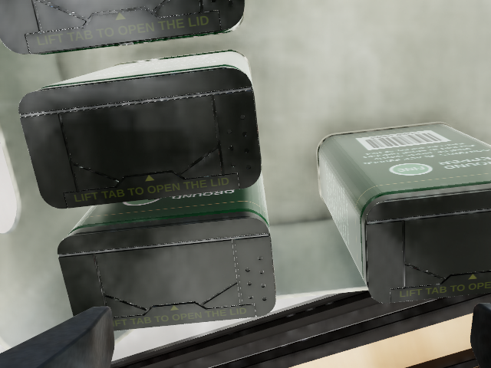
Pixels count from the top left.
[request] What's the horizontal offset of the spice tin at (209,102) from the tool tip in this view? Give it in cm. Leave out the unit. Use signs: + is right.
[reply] -1.9
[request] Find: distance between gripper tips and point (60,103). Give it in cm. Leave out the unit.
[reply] 7.7
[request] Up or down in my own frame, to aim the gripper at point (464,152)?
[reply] up
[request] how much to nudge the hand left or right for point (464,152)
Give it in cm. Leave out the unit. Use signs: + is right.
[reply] +6.1
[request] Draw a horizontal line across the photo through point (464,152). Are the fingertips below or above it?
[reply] below
